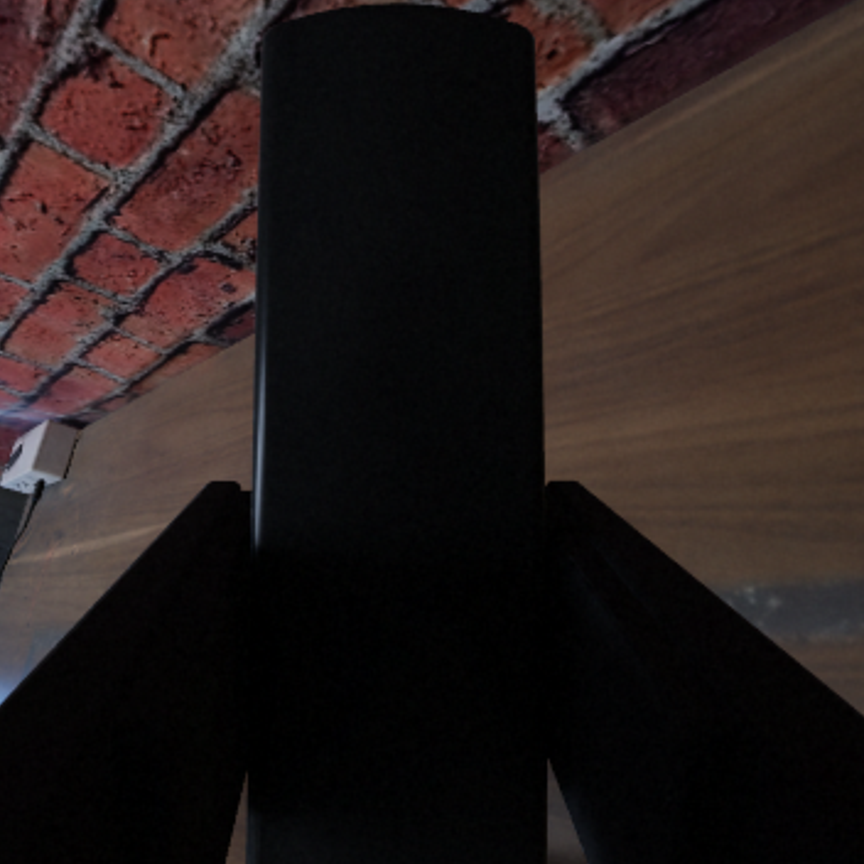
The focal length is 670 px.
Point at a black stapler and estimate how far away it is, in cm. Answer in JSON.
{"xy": [430, 671], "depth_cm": 5.8}
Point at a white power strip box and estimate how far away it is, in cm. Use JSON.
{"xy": [45, 462], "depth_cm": 88.3}
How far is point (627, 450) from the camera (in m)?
0.303
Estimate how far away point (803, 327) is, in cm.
26.5
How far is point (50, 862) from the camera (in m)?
0.030
